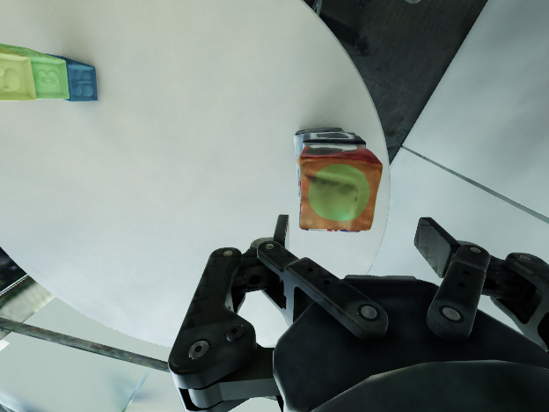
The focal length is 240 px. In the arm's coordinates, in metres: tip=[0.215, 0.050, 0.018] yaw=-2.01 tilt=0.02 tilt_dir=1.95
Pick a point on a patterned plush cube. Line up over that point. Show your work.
Patterned plush cube: at (321, 139)
Spot straight below the gripper: (338, 187)
Offset right in the image ~ -0.014 m
Offset up in the image ~ 0.031 m
Image right, in the arm's axes = (cos(yaw), sin(yaw)) = (cos(-2.01), sin(-2.01)) = (-0.425, -0.905)
Image up, in the arm's axes = (-sin(yaw), cos(yaw)) = (0.905, -0.425)
Move = offset right * image right + offset up * image up = -0.014 * (-0.425, -0.905) + 0.031 * (0.905, -0.425) = (0.034, -0.001) m
New position = tip + move = (0.215, 0.050) + (0.034, -0.001) = (0.249, 0.049) m
Length of the move = sqrt(0.034**2 + (-0.001)**2) = 0.034 m
Lined up before moving (within 0.02 m)? 0.034 >= 0.02, so no
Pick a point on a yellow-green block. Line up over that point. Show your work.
Yellow-green block: at (4, 65)
Spot straight below the gripper: (338, 187)
Offset right in the image ~ -0.395 m
Offset up in the image ~ 0.109 m
Image right, in the arm's axes = (cos(yaw), sin(yaw)) = (cos(-2.01), sin(-2.01)) = (-0.425, -0.905)
Image up, in the arm's axes = (-sin(yaw), cos(yaw)) = (0.905, -0.425)
Move = offset right * image right + offset up * image up = -0.395 * (-0.425, -0.905) + 0.109 * (0.905, -0.425) = (0.267, 0.311) m
New position = tip + move = (0.215, 0.050) + (0.267, 0.311) = (0.482, 0.361) m
Length of the move = sqrt(0.267**2 + 0.311**2) = 0.410 m
Lined up before moving (within 0.02 m)? 0.410 >= 0.02, so no
